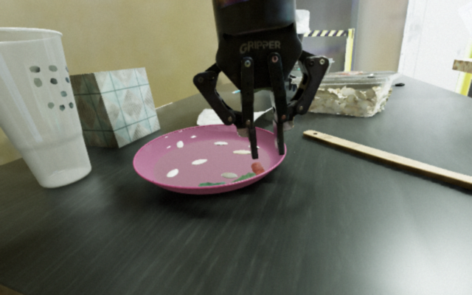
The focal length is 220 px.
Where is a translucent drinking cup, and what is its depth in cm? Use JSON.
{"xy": [49, 126], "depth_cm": 25.1}
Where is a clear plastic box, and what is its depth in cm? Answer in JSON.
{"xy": [341, 88], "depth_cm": 41.5}
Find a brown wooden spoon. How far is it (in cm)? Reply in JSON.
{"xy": [414, 167], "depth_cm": 22.1}
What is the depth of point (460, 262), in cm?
13.3
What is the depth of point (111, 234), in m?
0.19
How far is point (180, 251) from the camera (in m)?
0.16
